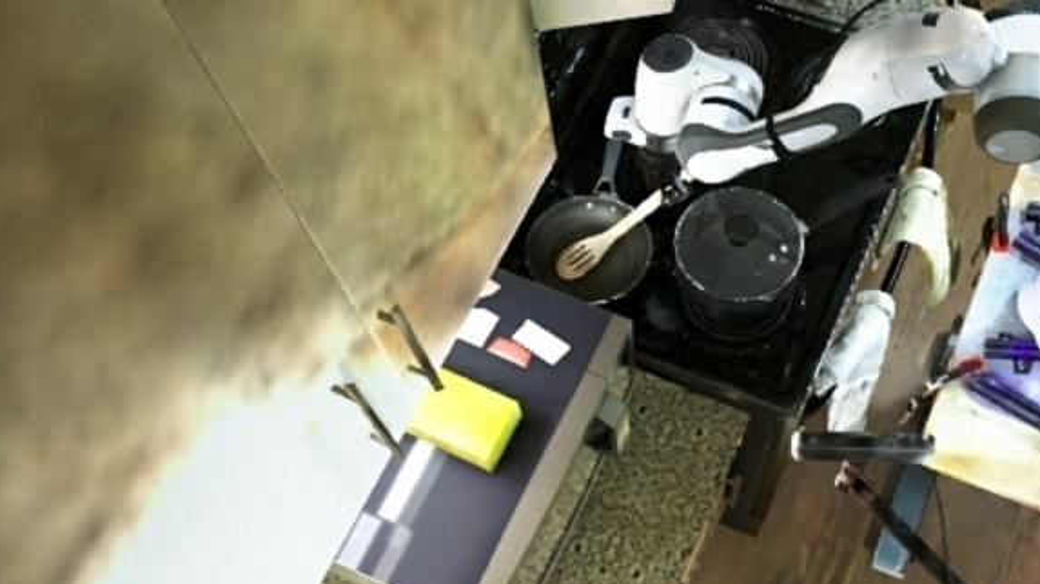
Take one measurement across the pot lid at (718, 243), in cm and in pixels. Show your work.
Actual span: about 20.3 cm
Edges: (673, 243), (801, 243)
Span in the image = 801 - 673 = 128 px
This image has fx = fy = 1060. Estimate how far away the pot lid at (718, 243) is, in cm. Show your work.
Depth = focal length * actual span / span in the image = 1060 * 20.3 / 128 = 168.1 cm
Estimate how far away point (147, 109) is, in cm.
60.5
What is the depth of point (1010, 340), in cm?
182.0
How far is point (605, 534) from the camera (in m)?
1.701
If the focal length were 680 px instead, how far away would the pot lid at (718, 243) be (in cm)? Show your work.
Depth = focal length * actual span / span in the image = 680 * 20.3 / 128 = 107.8 cm
